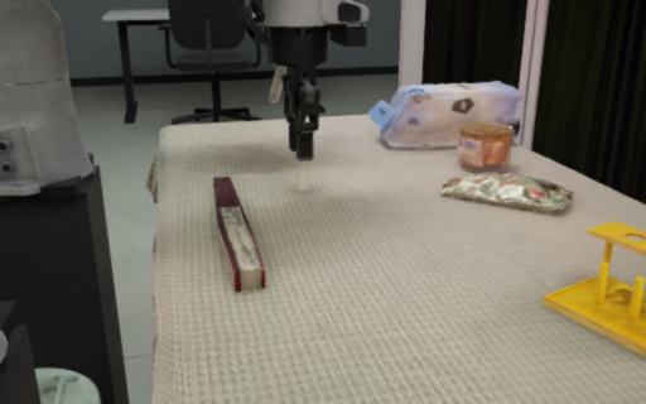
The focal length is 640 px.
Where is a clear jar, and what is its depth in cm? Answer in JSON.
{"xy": [493, 154], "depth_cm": 95.6}
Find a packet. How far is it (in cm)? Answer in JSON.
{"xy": [526, 187], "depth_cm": 83.7}
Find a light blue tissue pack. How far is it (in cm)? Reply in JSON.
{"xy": [496, 102], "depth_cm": 109.9}
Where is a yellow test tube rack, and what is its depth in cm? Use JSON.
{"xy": [607, 308], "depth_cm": 56.8}
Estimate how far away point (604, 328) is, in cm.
53.6
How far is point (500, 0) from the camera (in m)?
1.529
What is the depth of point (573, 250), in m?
0.702
